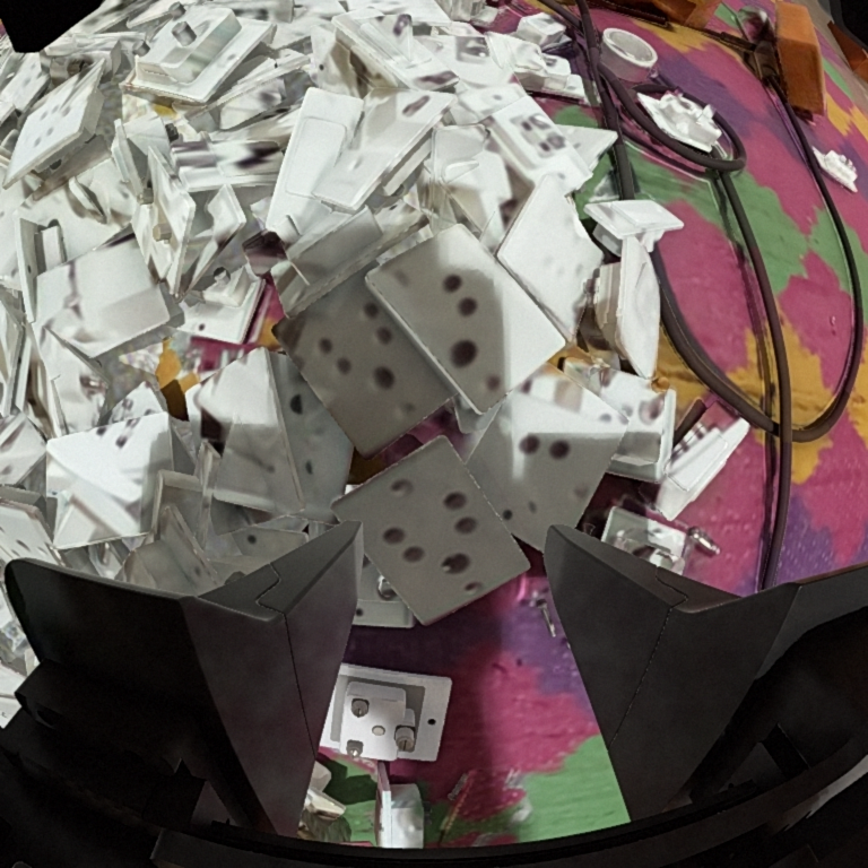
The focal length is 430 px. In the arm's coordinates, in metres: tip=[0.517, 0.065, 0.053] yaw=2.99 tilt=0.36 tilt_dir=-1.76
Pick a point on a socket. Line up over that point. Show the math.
Socket: at (431, 532)
Where the gripper would land: (446, 531)
Gap right in the picture ≈ -0.005 m
Gap up in the picture ≈ -0.001 m
Picture right, in the arm's axes = (cos(yaw), sin(yaw)) = (cos(2.99), sin(2.99)) = (-0.989, 0.151)
Picture up, in the arm's axes = (-sin(yaw), cos(yaw)) = (-0.151, -0.989)
Move = gap right · picture right + gap up · picture up = -0.005 · (-0.989, 0.151) + (-0.001) · (-0.151, -0.989) = (0.005, 0.000) m
Target = tip + move = (0.517, 0.065) + (0.005, 0.000) = (0.522, 0.065) m
Length of the move = √(0.005² + 0.000²) = 0.005 m
Lined up already (within 0.02 m)? 0.005 < 0.02, so yes
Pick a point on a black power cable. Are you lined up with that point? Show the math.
Black power cable: at (648, 126)
Where the gripper would land: (446, 531)
Gap right in the picture ≈ 0.107 m
Gap up in the picture ≈ 0.204 m
Picture right, in the arm's axes = (cos(yaw), sin(yaw)) = (cos(2.99), sin(2.99)) = (-0.989, 0.151)
Picture up, in the arm's axes = (-sin(yaw), cos(yaw)) = (-0.151, -0.989)
Move = gap right · picture right + gap up · picture up = 0.107 · (-0.989, 0.151) + 0.204 · (-0.151, -0.989) = (-0.137, -0.186) m
Target = tip + move = (0.517, 0.065) + (-0.137, -0.186) = (0.380, -0.121) m
Length of the move = √((-0.137)² + (-0.186)²) = 0.231 m
Lined up (within 0.02 m)? 0.231 ≥ 0.02, so no
